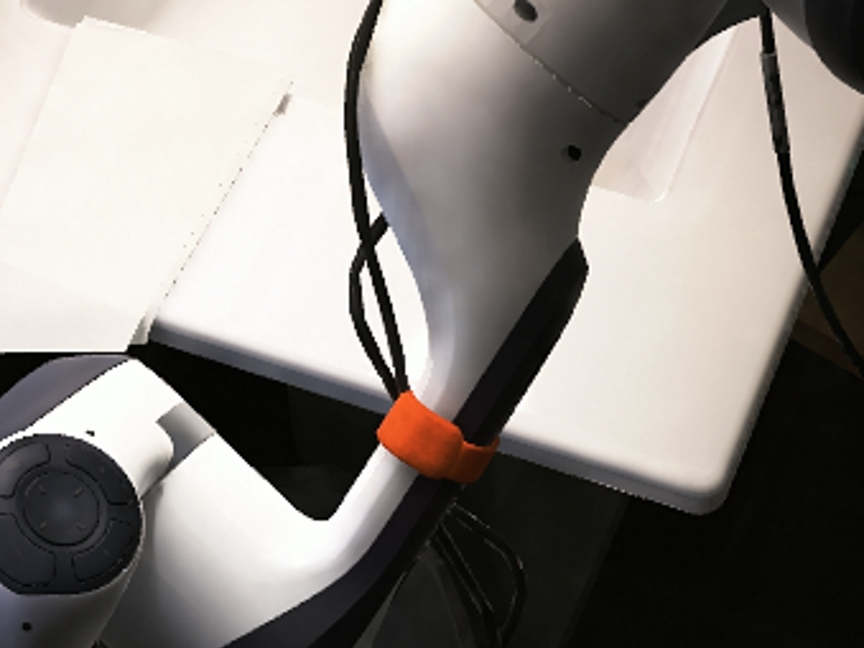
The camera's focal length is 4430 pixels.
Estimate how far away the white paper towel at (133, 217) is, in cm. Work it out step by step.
Physical size ~ 10.2 cm
Endpoints: (18, 170), (198, 244)
Size in the image = sqrt((198 - 18)**2 + (244 - 170)**2) = 195 px
Depth = focal length * physical size / size in the image = 4430 * 10.2 / 195 = 231.7 cm
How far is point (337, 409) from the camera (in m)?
2.917
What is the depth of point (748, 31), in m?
2.251
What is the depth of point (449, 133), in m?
1.759
